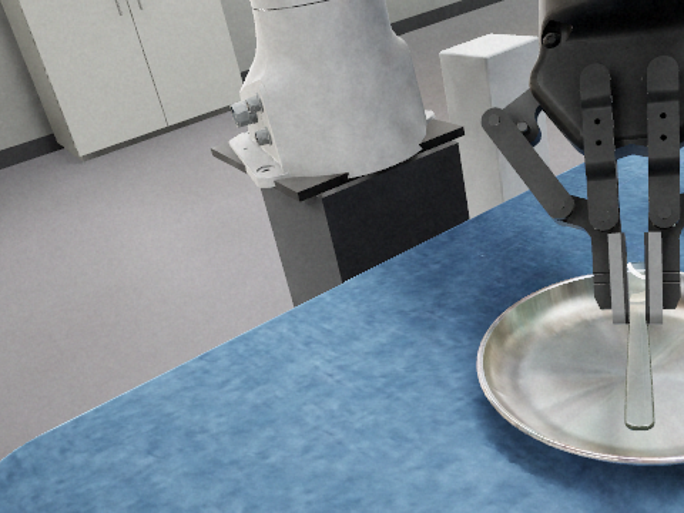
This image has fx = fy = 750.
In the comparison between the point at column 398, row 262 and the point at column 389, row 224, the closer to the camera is the point at column 398, row 262.
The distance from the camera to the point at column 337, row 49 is 59 cm.
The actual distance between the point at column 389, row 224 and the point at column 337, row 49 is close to 15 cm.
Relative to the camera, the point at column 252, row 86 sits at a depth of 66 cm.
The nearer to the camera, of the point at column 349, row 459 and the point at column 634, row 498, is the point at column 634, row 498.
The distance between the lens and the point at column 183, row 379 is 41 cm.
